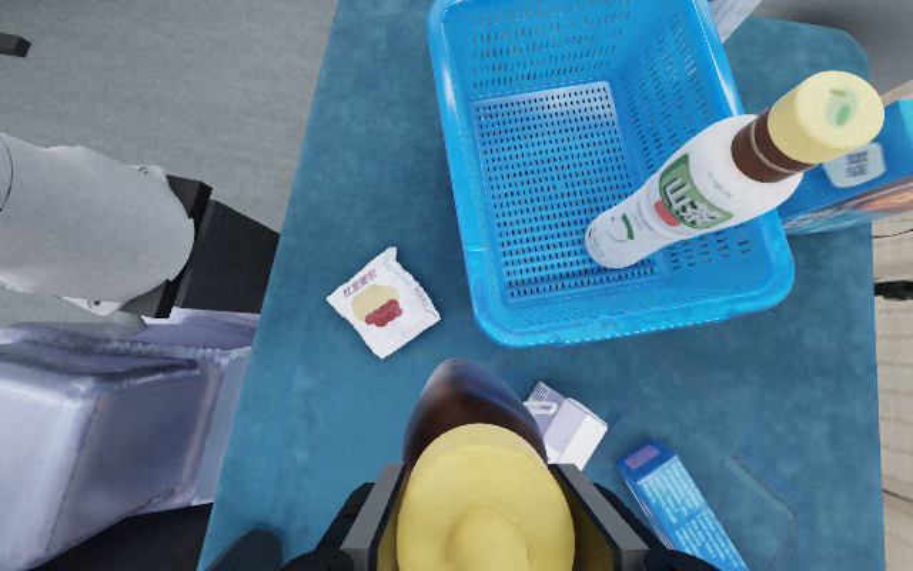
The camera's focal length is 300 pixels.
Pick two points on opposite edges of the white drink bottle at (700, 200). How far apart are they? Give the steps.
Physical size ≈ 6.2 cm
Opposite edges: (676, 152), (715, 231)
Size in pixels = sqrt((715 - 676)^2 + (231 - 152)^2) = 88 px
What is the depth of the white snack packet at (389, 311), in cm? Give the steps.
Physical size ≈ 9.8 cm
Opposite edges: (359, 271), (411, 339)
Size in pixels = sqrt((411 - 359)^2 + (339 - 271)^2) = 86 px
Distance from the camera = focal length * physical size / size in pixels = 300 * 9.8 / 86 = 34.2 cm
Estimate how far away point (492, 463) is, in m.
0.070
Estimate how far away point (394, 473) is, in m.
0.080
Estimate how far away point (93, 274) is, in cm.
30.2
